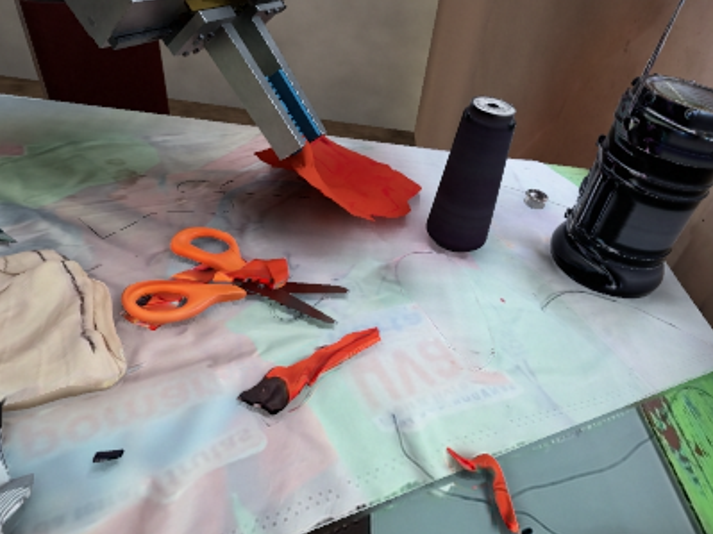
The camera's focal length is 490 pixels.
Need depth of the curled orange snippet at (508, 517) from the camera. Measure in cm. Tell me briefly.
Close to 22.3 cm.
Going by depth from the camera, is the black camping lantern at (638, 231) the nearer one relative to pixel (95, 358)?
no
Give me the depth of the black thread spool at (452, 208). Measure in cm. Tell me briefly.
Its depth is about 35.9 cm.
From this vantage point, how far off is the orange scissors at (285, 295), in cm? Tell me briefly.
It's about 32.2 cm away.
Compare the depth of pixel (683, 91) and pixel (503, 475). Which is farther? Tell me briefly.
Probably pixel (683, 91).
